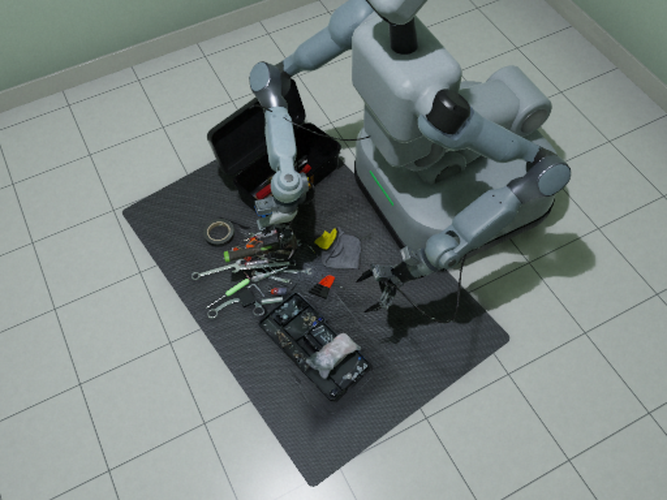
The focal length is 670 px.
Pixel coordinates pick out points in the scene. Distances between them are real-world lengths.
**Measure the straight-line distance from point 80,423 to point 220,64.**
1.58 m

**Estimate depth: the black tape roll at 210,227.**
2.39 m

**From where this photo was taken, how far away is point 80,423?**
2.04 m

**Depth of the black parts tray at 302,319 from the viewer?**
2.20 m

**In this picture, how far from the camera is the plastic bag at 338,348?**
2.09 m

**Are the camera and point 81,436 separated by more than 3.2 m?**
no

